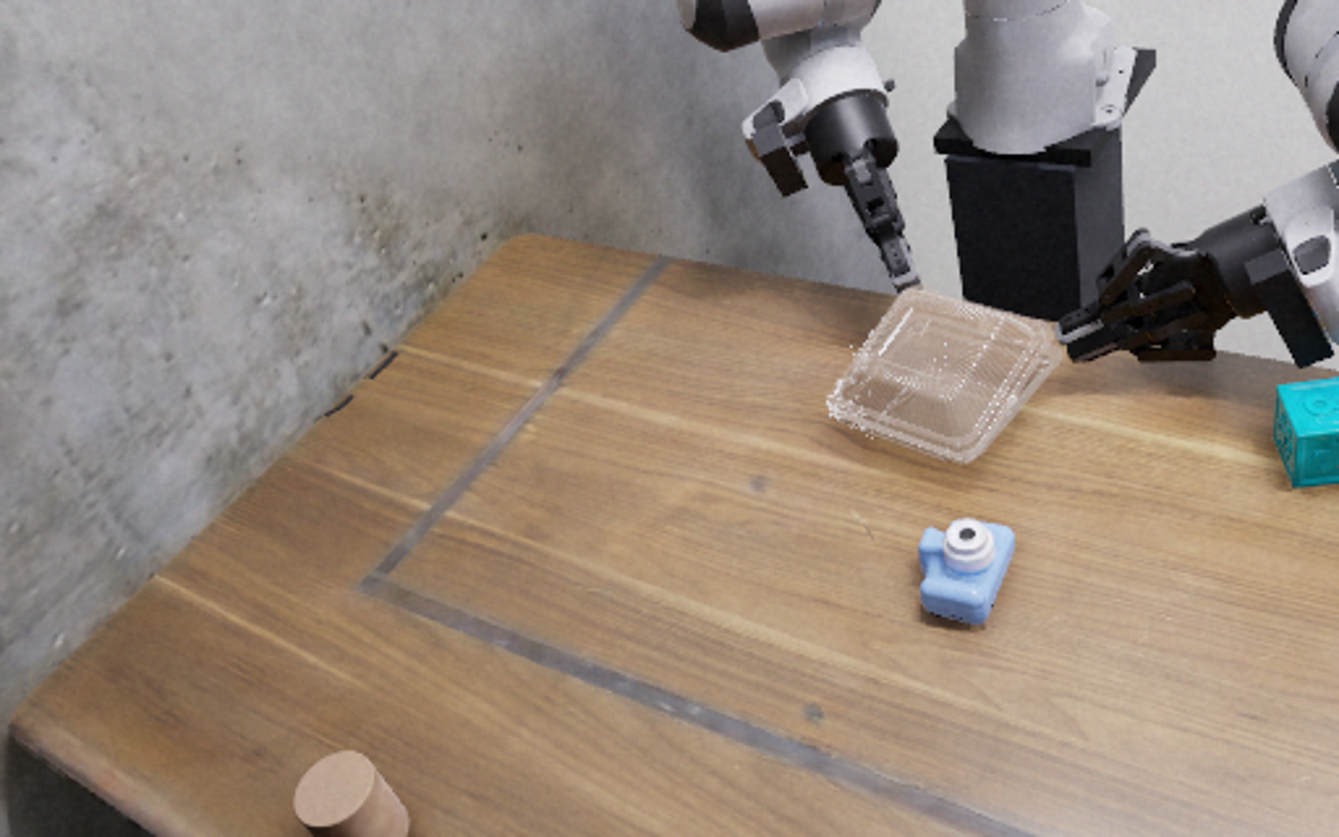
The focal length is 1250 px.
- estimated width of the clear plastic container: 0.131 m
